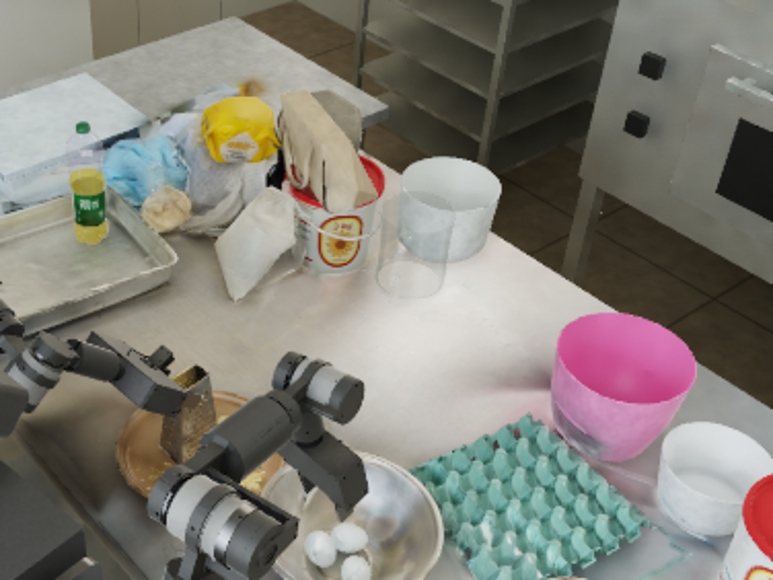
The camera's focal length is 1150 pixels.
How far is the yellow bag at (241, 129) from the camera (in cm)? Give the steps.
Real size ≈ 14.5 cm
Edges: (205, 139), (273, 122)
Size in pixels = √((273 - 205)² + (139 - 122)²) = 70 px
Depth = focal length × real size / size in pixels = 1150 × 14.5 / 70 = 238.2 cm
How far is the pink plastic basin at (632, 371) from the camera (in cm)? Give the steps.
Real size ≈ 25.6 cm
Edges: (574, 446), (649, 320)
Size in pixels = √((649 - 574)² + (446 - 320)²) = 147 px
Depth = focal length × real size / size in pixels = 1150 × 25.6 / 147 = 200.3 cm
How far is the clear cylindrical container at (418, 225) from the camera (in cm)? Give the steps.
Real size ≈ 21.3 cm
Edges: (410, 298), (420, 191)
Size in pixels = √((420 - 410)² + (298 - 191)²) = 107 px
Depth = focal length × real size / size in pixels = 1150 × 21.3 / 107 = 228.9 cm
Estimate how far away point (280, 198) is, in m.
2.222
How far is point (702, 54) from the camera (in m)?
2.670
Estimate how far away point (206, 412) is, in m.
1.874
